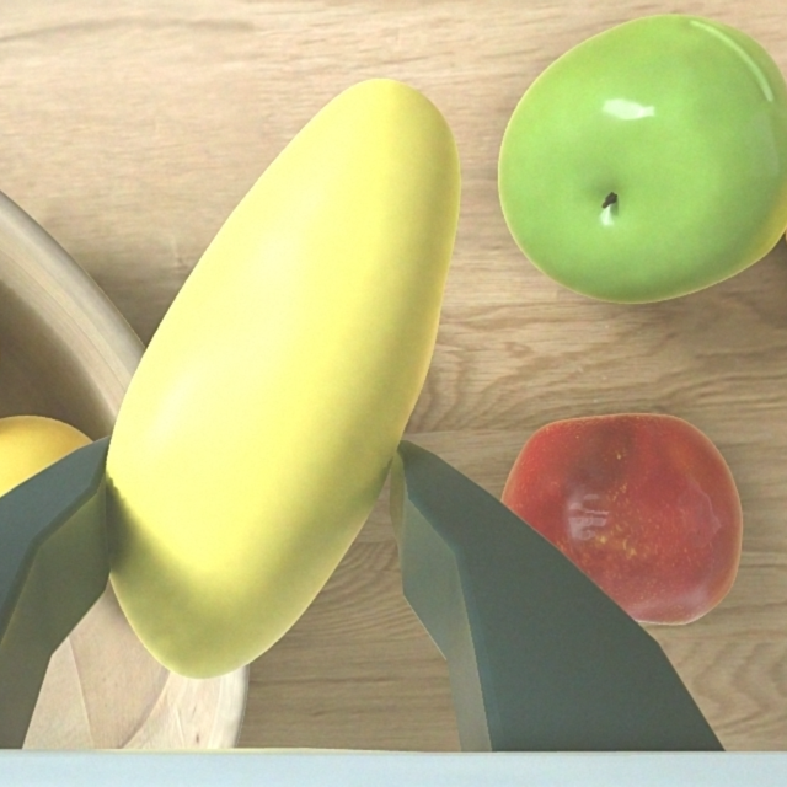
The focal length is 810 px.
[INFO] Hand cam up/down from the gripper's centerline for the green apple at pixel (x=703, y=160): up
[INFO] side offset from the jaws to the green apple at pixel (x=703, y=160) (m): right by 0.109
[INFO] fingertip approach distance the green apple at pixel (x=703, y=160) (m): 0.054
